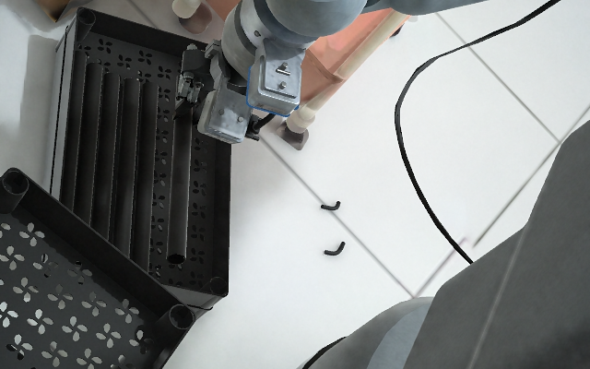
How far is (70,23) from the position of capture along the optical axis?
1.459 metres

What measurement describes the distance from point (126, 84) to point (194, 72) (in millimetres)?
227

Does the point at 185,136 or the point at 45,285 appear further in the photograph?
the point at 185,136

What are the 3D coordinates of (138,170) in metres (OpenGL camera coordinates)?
(-0.172, 0.016, -1.413)

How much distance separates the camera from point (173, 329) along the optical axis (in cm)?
103.7

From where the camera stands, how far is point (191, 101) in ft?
4.259

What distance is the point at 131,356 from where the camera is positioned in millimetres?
1042

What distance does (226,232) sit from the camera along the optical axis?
1407mm

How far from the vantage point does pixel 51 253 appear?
105.0 centimetres

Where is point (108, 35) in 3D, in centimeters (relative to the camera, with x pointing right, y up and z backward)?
(-21.6, 17.2, -149.0)

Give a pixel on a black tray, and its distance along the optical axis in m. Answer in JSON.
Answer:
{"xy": [57, 80], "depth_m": 1.455}

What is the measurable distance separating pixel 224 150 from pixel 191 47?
0.754 ft

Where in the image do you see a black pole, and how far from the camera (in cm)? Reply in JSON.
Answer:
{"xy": [179, 236], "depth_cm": 124.8}

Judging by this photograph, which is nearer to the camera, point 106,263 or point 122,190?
point 106,263

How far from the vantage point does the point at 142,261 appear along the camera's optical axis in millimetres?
1355

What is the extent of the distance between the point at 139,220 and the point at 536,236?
25.36 inches

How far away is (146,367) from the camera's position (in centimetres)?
104.4

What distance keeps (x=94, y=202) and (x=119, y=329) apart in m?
0.342

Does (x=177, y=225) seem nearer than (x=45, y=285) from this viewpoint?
No
